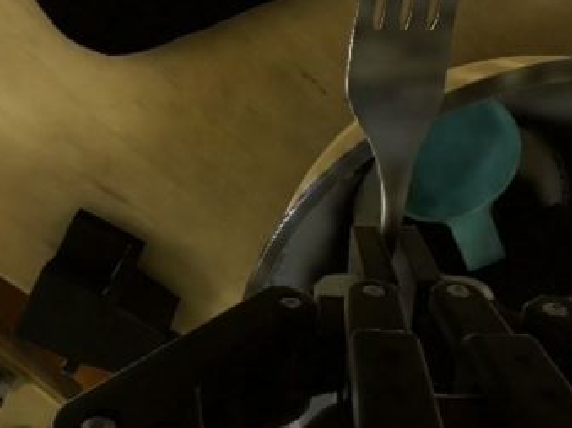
**Question:** What's the 3D distance the spot at (395, 155) to the metal fork seen at (395, 78)? Use cm. Leave out the unit.
**Answer:** 2.0

**Question:** ok so the spot at (395, 155) and the spot at (80, 321), which one is further away from the camera in this shot
**Answer:** spot at (80, 321)

**Question:** does the metal fork seen at (395, 78) sit closer to the lens than the spot at (208, 371) does
Write 1 for yes and 0 for no.
**Answer:** 0

**Question:** In this picture, how far from the camera is the spot at (98, 245)? Use cm. Leave out the unit.
**Answer:** 36.7

**Question:** I'd like to know which is nearer the camera: the spot at (292, 418) or the spot at (34, 14).
**Answer:** spot at (292, 418)

**Question:** Where along the depth axis is the spot at (242, 147), counting from the camera? Use cm. Leave out the unit.
**Answer:** 35.0

**Question:** I'd like to know the distance between the spot at (80, 321) and the spot at (292, 418). Use cm. Leave out the unit.
**Answer:** 26.7

